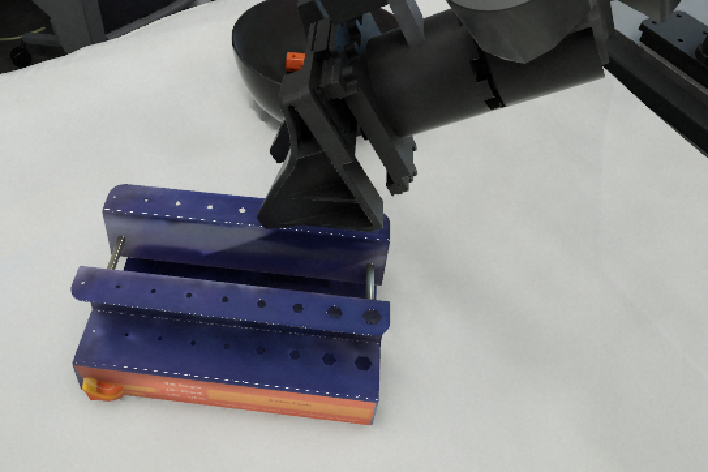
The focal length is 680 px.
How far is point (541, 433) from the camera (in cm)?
42.6
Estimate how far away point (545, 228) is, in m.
0.548
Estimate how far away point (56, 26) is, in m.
1.631
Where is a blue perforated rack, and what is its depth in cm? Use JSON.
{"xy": [193, 305], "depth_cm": 39.4}
